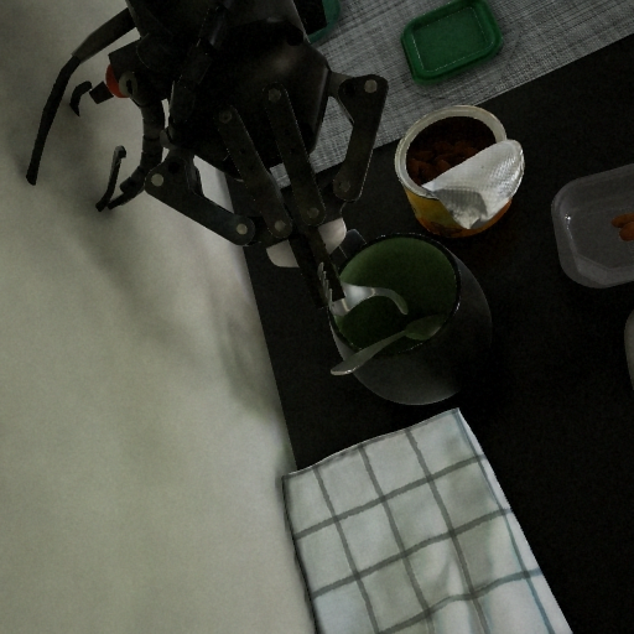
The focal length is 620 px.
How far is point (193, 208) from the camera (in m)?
0.303
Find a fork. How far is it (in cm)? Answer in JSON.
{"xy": [362, 292], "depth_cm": 35.2}
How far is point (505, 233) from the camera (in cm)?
50.1
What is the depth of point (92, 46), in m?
0.297
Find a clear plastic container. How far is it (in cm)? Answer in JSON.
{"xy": [572, 214], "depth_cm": 48.3}
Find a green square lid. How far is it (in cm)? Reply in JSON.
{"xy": [445, 29], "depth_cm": 60.7}
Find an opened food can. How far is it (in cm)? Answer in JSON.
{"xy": [473, 182], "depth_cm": 44.9}
